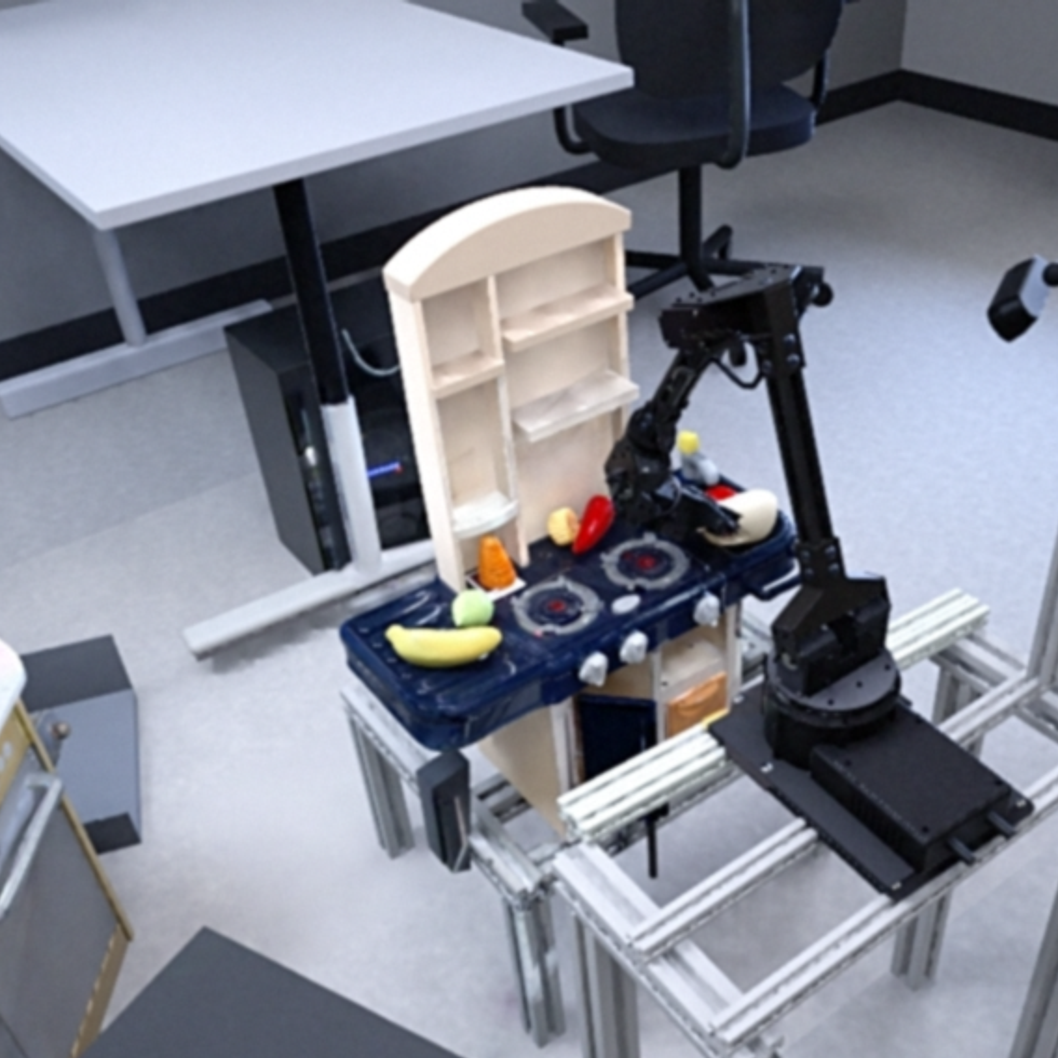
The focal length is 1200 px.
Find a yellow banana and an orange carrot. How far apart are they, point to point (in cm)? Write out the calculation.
Yellow banana: at (451, 643), depth: about 107.3 cm
Orange carrot: at (496, 572), depth: about 117.2 cm
Offset across the image: about 7.3 cm
Depth offset = 117.2 - 107.3 = 9.9 cm
Total distance = sqrt(offset across the image^2 + depth offset^2) = sqrt(7.3^2 + 9.9^2) = 12.3 cm
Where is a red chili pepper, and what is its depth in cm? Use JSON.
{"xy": [591, 518], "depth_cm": 122.4}
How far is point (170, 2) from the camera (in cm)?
232.1
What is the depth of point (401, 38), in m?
1.984
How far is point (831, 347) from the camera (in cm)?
269.3
